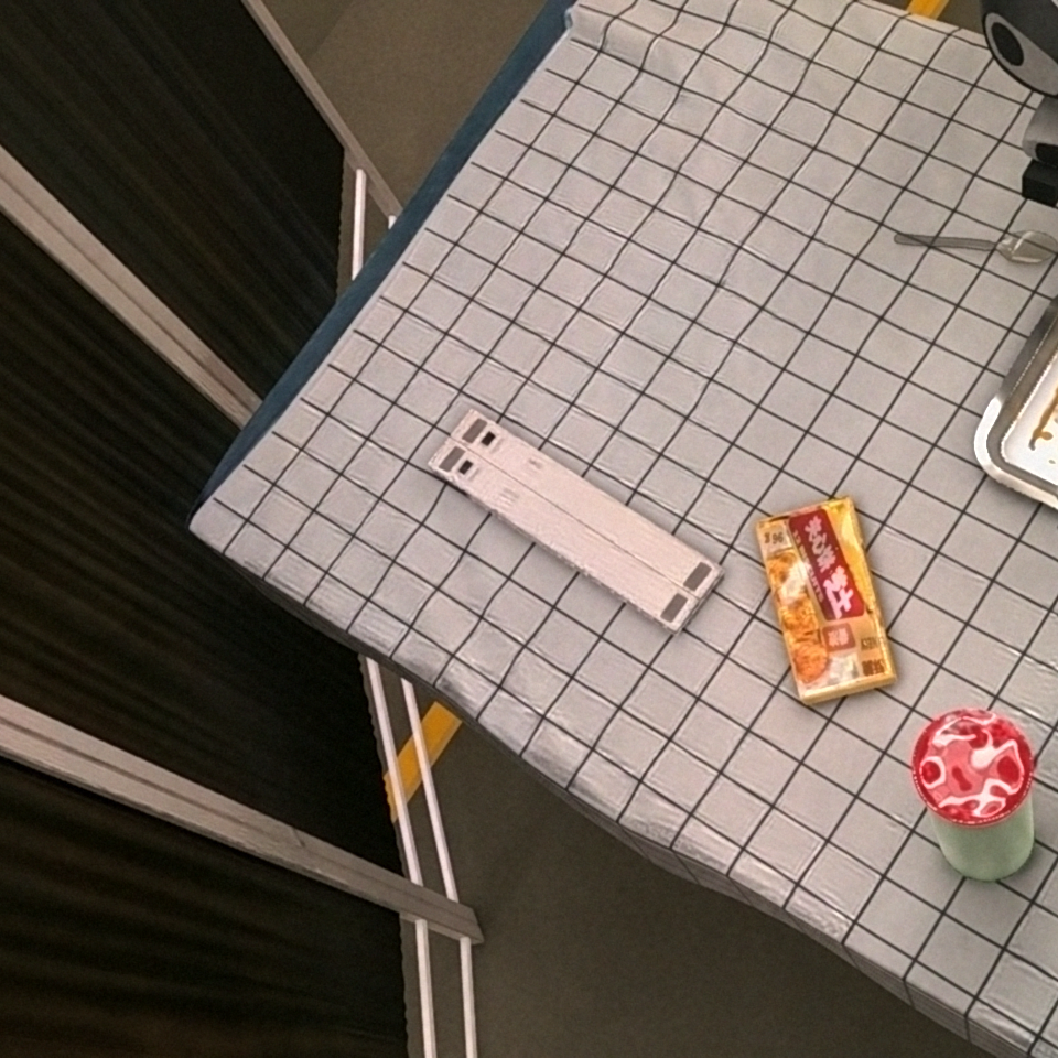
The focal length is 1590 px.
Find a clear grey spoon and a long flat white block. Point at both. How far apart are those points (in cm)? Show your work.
Clear grey spoon: pixel (1040, 243), depth ~ 127.9 cm
Long flat white block: pixel (594, 548), depth ~ 126.7 cm
Difference in the image plane ~ 43.4 cm
Depth difference = 127.9 - 126.7 = 1.2 cm
Straight-line distance = sqrt(difference in the image plane**2 + depth difference**2) = sqrt(43.4**2 + 1.2**2) = 43.4 cm
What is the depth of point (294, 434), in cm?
139.3
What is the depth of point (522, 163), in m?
1.443
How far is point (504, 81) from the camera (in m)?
1.488
